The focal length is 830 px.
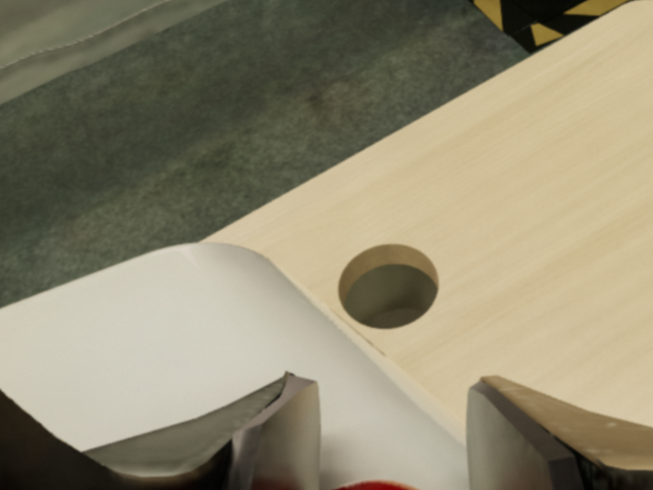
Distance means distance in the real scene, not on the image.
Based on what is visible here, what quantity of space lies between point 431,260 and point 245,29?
128.6 cm

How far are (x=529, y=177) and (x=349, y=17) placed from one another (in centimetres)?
121.5

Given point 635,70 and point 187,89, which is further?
point 187,89

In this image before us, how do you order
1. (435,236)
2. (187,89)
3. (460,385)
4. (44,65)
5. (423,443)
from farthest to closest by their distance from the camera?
(44,65)
(187,89)
(435,236)
(460,385)
(423,443)

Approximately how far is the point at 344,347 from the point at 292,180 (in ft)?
3.95

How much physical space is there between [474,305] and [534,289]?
0.03 metres

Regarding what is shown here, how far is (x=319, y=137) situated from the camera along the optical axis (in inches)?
55.22

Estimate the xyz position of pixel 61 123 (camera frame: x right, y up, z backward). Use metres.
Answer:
(-0.479, 0.220, -1.534)

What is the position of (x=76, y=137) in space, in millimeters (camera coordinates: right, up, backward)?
(-445, 192, -1506)

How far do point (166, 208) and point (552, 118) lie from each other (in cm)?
99.4

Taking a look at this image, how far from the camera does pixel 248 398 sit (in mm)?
99

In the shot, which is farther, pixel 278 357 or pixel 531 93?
pixel 531 93

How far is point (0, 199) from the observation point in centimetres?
144.5

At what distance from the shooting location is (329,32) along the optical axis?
155.9 centimetres

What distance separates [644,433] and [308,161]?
1.32 metres

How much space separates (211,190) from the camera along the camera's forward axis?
137.3 cm

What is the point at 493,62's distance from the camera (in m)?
1.44

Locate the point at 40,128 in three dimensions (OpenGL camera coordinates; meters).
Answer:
(-0.517, 0.212, -1.536)

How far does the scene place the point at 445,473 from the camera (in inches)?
5.14

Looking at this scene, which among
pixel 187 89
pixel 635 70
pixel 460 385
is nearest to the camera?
pixel 460 385

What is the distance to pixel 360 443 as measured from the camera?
134 mm

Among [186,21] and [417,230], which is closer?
[417,230]

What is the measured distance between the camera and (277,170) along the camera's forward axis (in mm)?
1374
